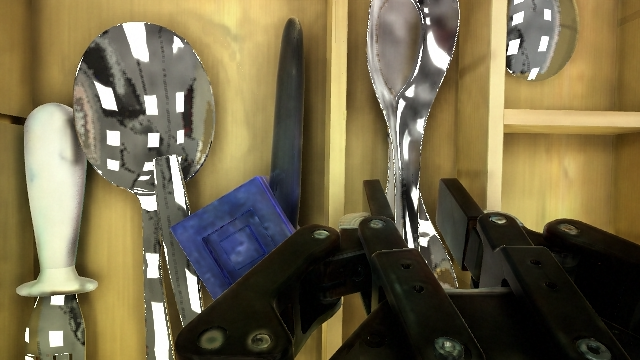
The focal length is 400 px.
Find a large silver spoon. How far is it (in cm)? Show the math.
Position in the image: (114, 107)
Opposite edges: (144, 22), (144, 311)
Size in pixels = 311 - 22 = 289 px
Physical size ~ 12.9 cm
Distance = focal length * physical size / size in pixels = 400 * 12.9 / 289 = 17.9 cm
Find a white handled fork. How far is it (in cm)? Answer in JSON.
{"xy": [43, 150], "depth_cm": 17.3}
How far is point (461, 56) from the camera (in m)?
0.192
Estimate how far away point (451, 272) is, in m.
0.184
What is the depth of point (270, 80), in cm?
19.2
